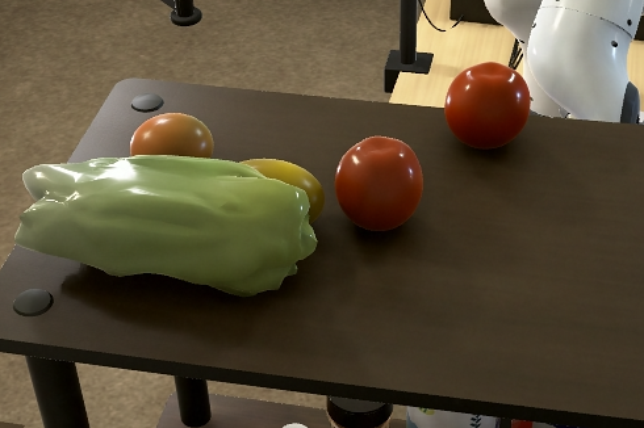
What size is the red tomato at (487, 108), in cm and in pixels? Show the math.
True size ≈ 5.9 cm
Edge pixels: (487, 62), (487, 148)
Size in pixels = 148 − 62 = 86 px
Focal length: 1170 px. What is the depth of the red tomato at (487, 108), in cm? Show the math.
Distance from the camera = focal length × true size / size in pixels = 1170 × 5.9 / 86 = 80.3 cm
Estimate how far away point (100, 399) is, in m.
2.614
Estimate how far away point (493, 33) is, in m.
2.272
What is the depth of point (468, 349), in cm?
68.2
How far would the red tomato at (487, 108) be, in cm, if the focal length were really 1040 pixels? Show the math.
Distance from the camera = focal length × true size / size in pixels = 1040 × 5.9 / 86 = 71.3 cm
